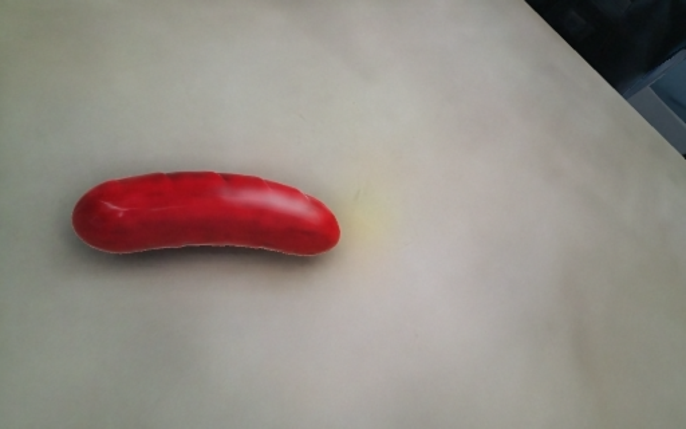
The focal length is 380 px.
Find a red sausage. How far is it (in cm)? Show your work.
Pixel: (278, 215)
Endpoints: (205, 245), (206, 171)
Apparent size = √((206 - 205)² + (245 - 171)²) = 74 px
Physical size ≈ 2.7 cm
Depth = focal length · physical size / apparent size = 380 · 2.7 / 74 = 13.9 cm
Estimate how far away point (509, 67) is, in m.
0.366
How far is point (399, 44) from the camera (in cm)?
29.4
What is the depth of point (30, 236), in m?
0.128
